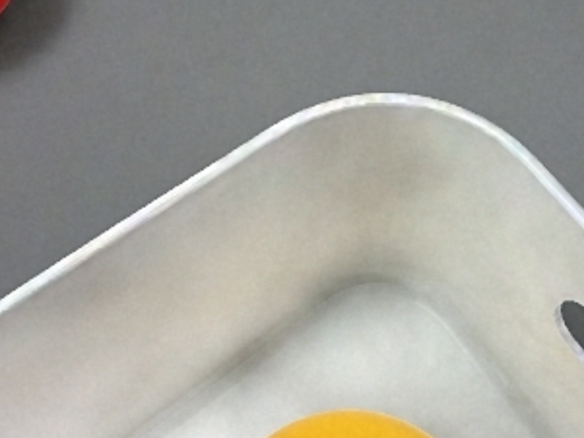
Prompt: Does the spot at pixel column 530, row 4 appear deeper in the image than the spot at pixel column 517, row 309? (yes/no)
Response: Yes.

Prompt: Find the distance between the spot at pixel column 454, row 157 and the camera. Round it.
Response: ~0.15 m.

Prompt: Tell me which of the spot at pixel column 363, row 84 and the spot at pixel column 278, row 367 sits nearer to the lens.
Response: The spot at pixel column 278, row 367.

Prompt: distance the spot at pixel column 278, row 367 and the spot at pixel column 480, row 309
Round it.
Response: ~0.07 m.

